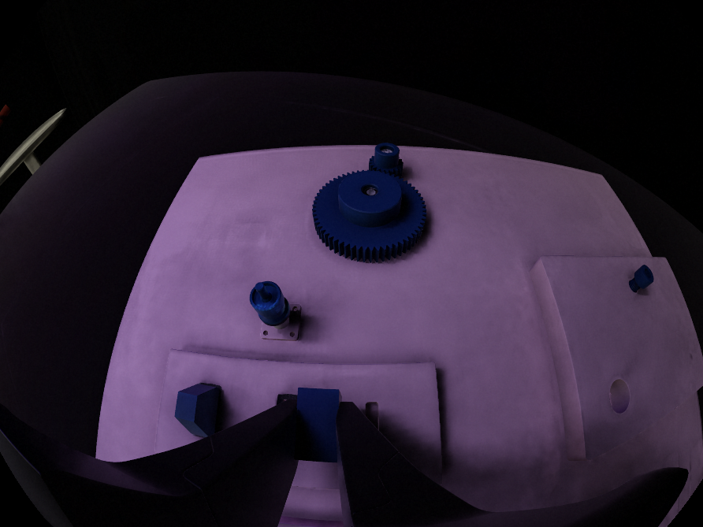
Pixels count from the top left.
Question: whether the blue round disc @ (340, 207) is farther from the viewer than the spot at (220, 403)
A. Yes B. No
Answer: A

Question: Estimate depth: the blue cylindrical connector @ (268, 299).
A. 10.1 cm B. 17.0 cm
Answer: A

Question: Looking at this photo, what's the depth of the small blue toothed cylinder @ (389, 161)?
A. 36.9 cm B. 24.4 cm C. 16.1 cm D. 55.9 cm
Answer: C

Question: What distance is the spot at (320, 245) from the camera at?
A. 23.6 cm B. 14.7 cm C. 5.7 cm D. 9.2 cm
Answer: B

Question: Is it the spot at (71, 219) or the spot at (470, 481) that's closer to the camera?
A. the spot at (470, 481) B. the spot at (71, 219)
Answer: A

